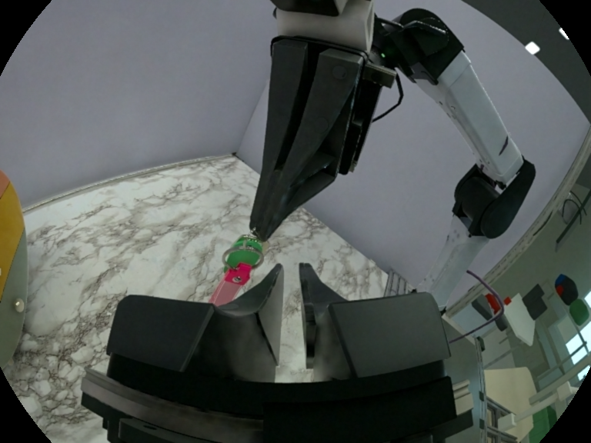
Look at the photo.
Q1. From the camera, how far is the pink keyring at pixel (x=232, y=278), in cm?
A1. 16.5 cm.

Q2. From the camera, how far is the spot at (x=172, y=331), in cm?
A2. 3.2 cm.

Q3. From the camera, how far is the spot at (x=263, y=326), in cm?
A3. 7.2 cm.

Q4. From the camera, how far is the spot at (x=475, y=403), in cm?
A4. 38.1 cm.

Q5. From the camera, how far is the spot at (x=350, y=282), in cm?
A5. 58.8 cm.

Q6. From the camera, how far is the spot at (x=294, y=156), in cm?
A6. 12.8 cm.

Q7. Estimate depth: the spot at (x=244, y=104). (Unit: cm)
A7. 72.5 cm.

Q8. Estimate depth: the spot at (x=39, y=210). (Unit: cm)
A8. 25.9 cm.

